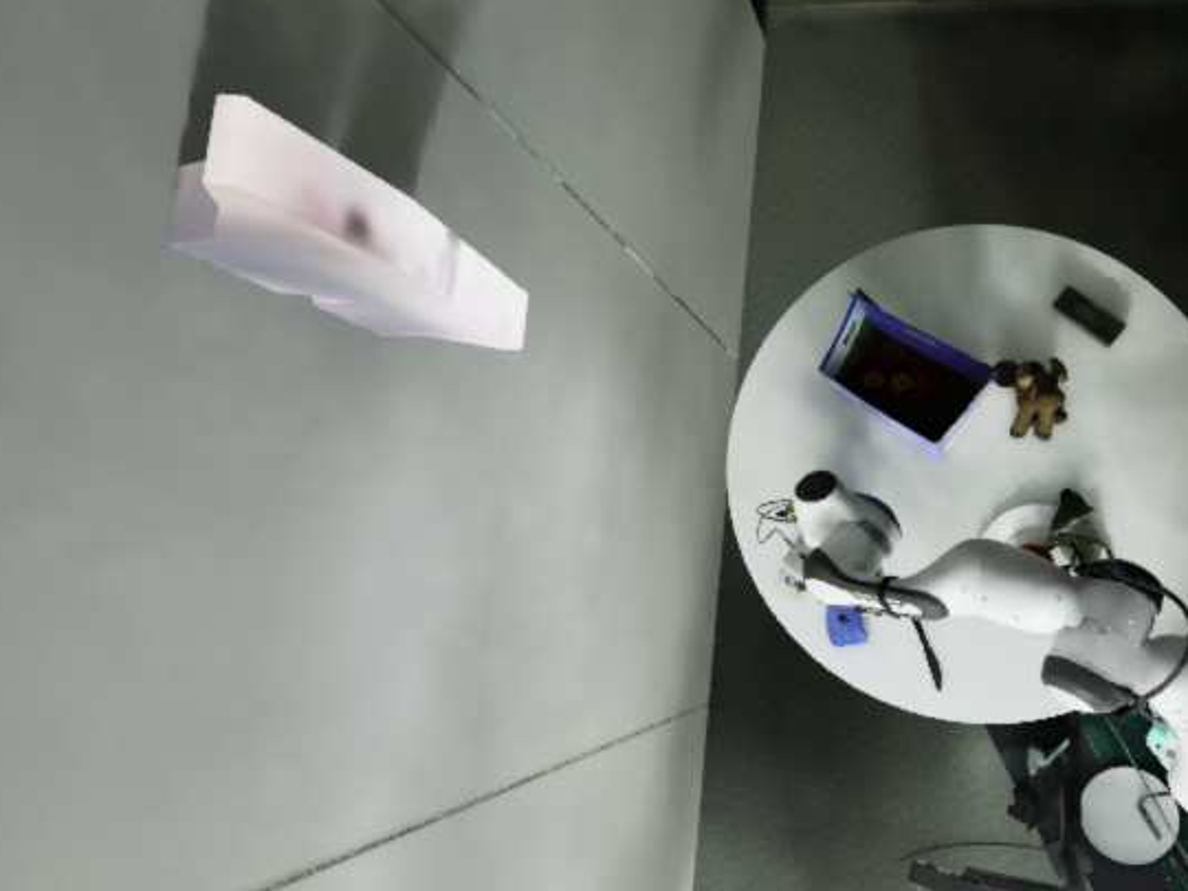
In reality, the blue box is 0.17 m wide.
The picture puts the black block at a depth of 2.02 m.
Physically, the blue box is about 0.26 m in length.
